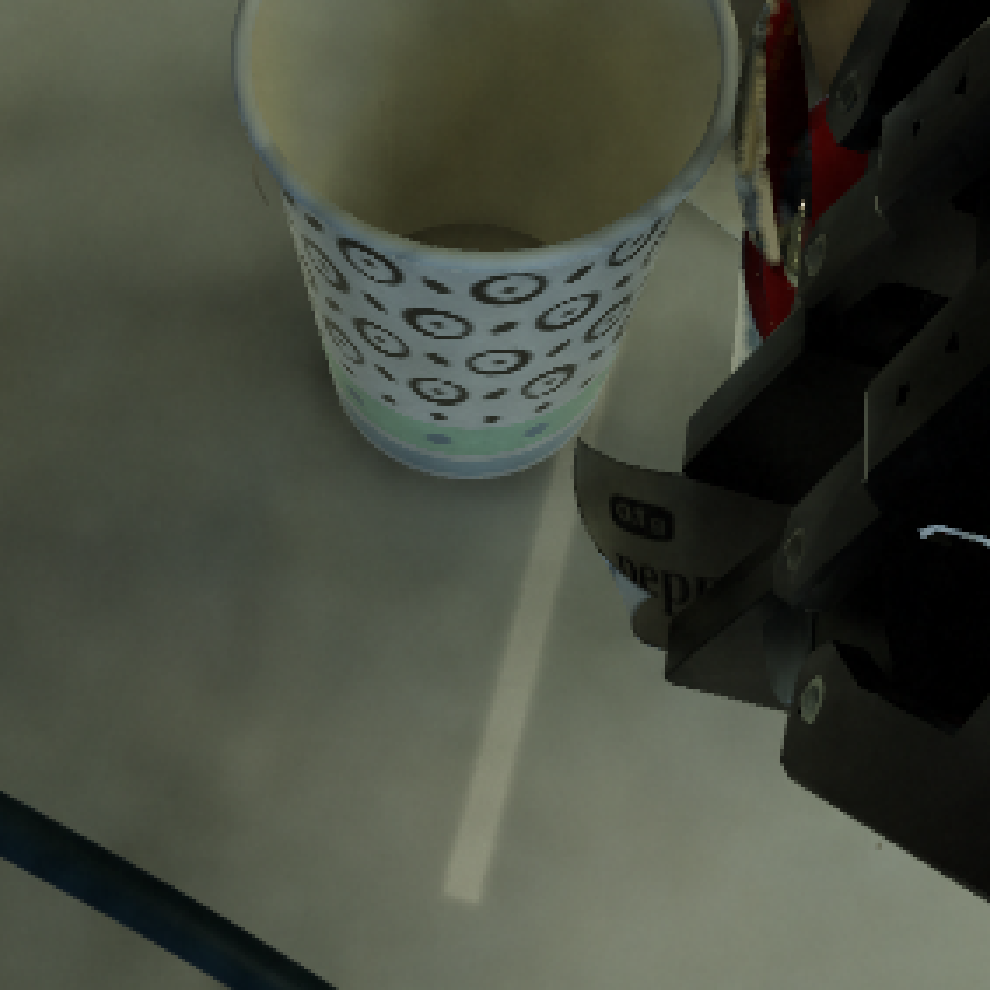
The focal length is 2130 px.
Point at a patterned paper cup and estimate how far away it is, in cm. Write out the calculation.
Position in the image: (481, 278)
Edge pixels: (231, 37), (660, 246)
Span in the image = √((660 − 231)² + (246 − 37)²) = 477 px
Real span ≈ 8.3 cm
Distance from the camera = focal length × real span / span in the image = 2130 × 8.3 / 477 = 37.1 cm
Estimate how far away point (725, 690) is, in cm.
25.8
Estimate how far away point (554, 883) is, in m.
0.415
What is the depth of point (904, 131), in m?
0.213
